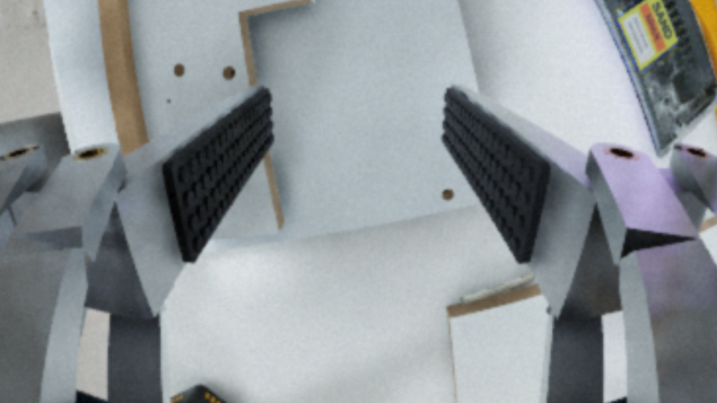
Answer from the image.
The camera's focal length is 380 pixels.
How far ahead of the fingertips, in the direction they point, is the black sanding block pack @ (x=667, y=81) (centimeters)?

approximately 7.7 cm

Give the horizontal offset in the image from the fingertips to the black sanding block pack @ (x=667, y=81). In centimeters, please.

21.6 cm right

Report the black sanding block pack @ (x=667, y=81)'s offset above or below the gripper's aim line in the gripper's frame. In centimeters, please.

1.1 cm up

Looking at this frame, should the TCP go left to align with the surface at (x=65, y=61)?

yes

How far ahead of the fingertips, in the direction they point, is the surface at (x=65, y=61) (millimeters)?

approximately 66 mm

